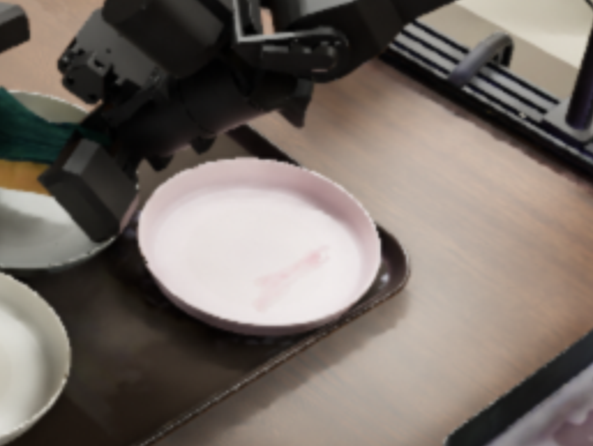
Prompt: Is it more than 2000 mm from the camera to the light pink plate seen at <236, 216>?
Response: Nope

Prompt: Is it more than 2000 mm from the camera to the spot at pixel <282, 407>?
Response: Nope

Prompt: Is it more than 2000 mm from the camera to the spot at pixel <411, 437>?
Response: Nope

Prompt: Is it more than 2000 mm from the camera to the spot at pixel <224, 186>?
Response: Nope

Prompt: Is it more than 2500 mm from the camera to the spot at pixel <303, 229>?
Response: Nope

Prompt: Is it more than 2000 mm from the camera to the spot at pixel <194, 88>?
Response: Nope

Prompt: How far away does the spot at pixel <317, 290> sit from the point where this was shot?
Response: Roughly 1115 mm.

